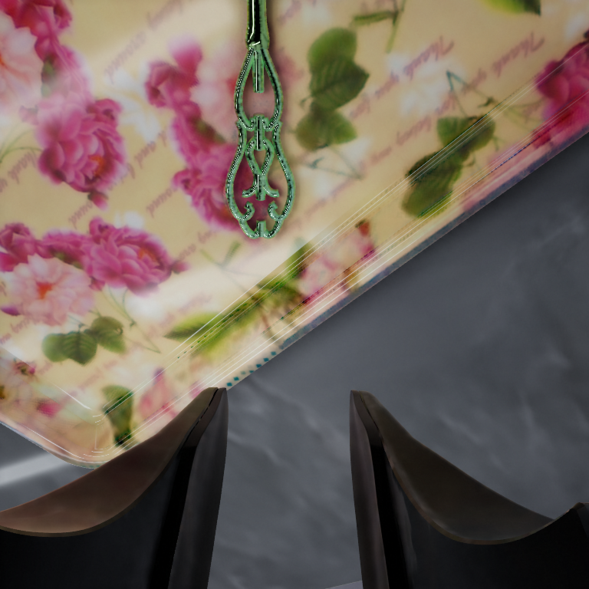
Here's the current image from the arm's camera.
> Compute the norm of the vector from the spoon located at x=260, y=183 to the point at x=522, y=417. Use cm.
approx. 16.1 cm
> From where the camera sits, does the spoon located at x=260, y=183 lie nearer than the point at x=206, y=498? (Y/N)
N
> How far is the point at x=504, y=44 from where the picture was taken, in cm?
approx. 17.0 cm
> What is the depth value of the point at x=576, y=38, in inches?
approx. 6.7 in
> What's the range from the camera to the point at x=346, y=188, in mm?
approx. 196 mm
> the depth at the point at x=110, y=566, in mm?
approx. 69 mm
